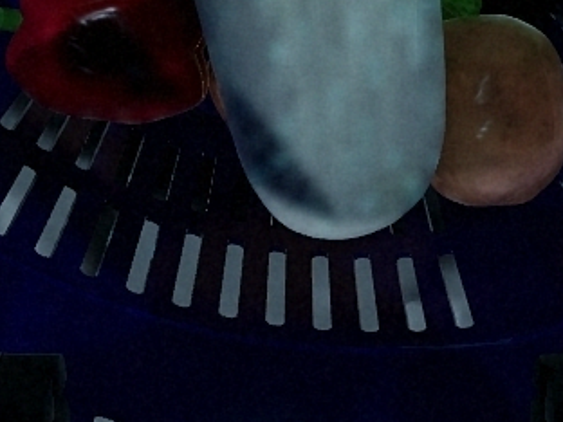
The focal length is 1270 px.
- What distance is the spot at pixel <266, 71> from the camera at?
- About 34.2 cm from the camera.
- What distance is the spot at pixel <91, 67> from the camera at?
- About 42.0 cm from the camera.
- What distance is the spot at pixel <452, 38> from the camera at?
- About 39.7 cm from the camera.
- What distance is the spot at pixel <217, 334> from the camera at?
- About 38.6 cm from the camera.
